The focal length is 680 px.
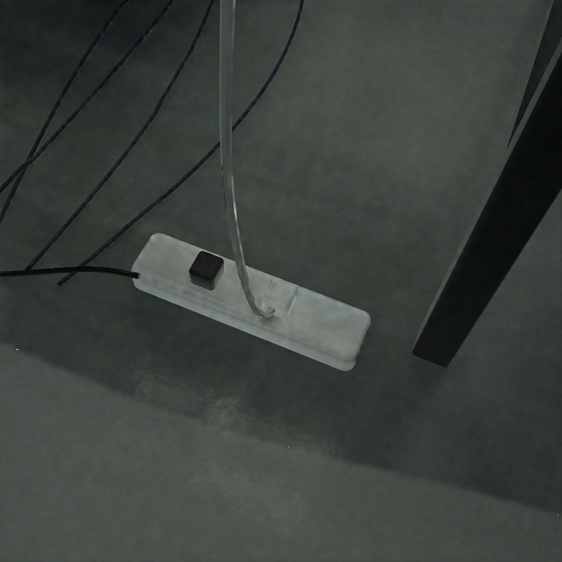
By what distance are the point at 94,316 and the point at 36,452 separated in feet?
0.48

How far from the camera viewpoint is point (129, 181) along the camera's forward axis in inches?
31.29

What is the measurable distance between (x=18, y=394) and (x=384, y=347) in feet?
1.20

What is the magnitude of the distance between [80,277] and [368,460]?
355 millimetres

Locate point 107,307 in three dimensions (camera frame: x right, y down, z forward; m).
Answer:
(-0.181, 0.028, 0.708)

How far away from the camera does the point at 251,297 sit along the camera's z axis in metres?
0.62

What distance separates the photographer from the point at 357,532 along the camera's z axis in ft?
1.98

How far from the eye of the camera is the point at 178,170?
0.81 metres

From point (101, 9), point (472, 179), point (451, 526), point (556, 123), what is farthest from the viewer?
point (101, 9)

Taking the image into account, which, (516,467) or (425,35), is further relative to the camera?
(425,35)

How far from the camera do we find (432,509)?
2.023 feet

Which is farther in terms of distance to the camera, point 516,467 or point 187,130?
point 187,130

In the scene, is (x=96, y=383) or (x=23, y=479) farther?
(x=96, y=383)

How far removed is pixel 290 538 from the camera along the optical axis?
598 millimetres

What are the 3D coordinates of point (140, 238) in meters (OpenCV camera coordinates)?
(-0.156, -0.048, 0.755)

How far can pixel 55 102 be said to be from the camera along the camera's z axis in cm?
85.5

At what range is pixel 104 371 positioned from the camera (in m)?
0.67

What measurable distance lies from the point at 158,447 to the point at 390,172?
0.42m

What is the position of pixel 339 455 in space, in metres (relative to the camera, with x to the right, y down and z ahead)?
(0.055, 0.165, 0.638)

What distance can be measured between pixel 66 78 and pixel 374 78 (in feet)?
1.32

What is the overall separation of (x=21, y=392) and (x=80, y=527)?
0.478 ft

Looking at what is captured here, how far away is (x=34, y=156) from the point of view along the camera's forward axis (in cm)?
80.1

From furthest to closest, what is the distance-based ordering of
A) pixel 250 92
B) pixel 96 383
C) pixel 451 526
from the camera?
pixel 250 92 > pixel 96 383 > pixel 451 526
